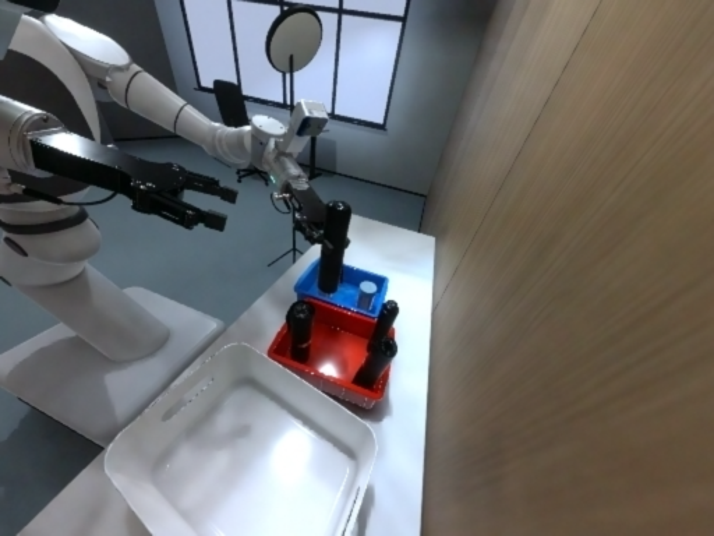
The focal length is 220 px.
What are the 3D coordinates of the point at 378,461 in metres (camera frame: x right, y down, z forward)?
(0.038, 0.342, 0.388)

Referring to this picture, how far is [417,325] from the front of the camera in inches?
25.66

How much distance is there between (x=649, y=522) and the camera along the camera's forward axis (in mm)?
112

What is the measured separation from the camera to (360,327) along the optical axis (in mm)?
564

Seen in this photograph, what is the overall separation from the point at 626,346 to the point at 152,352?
1.199 meters

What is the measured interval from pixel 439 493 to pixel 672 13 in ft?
1.921

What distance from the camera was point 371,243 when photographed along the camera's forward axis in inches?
39.35

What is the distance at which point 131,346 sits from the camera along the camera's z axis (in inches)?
30.95

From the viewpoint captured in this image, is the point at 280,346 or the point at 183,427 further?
the point at 280,346

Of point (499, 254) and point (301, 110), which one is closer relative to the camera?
point (301, 110)

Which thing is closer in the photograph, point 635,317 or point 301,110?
point 635,317

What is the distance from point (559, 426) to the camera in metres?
0.174

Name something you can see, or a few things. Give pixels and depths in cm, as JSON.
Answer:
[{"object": "white box", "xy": [236, 485], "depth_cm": 33.5}]

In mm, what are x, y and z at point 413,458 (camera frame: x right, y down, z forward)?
(103, 347, 399)

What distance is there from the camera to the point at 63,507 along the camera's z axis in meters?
0.297

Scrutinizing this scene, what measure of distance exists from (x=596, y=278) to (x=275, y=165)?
449 mm

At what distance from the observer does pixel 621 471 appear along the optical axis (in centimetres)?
12.9

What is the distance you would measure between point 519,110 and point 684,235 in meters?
0.532
